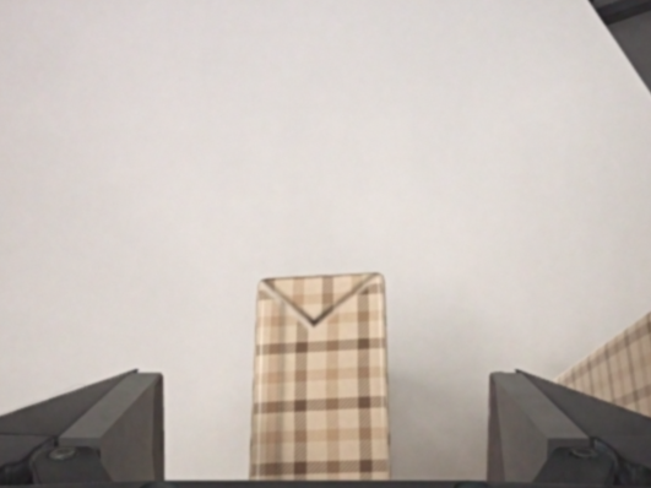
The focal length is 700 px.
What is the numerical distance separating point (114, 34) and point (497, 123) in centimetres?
18.1

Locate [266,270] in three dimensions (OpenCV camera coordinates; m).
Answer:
(-0.024, 0.011, 0.283)

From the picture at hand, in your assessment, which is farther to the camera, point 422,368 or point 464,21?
point 464,21

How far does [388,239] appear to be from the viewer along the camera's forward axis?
0.287m

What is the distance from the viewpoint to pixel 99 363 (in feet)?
0.883

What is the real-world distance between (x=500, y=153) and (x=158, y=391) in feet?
0.692

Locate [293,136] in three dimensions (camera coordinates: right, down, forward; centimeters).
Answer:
(-1.4, -4.7, 30.6)

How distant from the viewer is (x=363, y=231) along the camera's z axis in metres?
0.289

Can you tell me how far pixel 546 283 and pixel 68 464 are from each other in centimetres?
22.3

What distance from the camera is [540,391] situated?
12.3 centimetres

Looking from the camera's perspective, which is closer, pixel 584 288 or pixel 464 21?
pixel 584 288

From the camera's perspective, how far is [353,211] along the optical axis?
292 millimetres

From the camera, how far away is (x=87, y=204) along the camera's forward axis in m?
0.295

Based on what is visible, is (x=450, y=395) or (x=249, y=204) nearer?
(x=450, y=395)

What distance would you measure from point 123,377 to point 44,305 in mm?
162

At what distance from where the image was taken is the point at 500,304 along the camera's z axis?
27.6 cm

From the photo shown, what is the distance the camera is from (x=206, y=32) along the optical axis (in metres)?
0.328
